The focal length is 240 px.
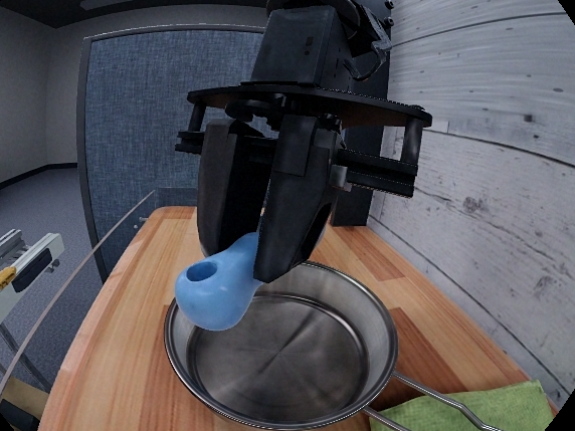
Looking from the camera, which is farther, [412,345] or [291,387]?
[412,345]

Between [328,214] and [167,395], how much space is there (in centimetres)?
9.9

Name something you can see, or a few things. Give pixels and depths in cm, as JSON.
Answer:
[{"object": "silver metal pan", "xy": [300, 325], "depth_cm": 12.1}, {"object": "scoop", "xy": [217, 292], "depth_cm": 5.9}]

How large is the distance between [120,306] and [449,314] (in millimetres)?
212

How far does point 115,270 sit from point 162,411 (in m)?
0.113

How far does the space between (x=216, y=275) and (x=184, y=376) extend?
0.037 m

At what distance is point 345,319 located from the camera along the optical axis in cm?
12.4

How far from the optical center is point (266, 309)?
130 millimetres

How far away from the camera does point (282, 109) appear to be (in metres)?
0.069

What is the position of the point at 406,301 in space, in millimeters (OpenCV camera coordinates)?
(83, 60, 145)

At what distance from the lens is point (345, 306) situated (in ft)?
0.410

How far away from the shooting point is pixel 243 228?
9.0cm

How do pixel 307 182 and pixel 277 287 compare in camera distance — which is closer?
pixel 307 182

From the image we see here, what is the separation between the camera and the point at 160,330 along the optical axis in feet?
0.338

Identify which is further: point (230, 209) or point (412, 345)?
point (412, 345)

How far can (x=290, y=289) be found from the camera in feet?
0.463

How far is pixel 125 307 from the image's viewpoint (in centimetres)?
11.0

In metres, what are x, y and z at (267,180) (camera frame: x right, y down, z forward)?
(-0.008, -0.014, 0.097)
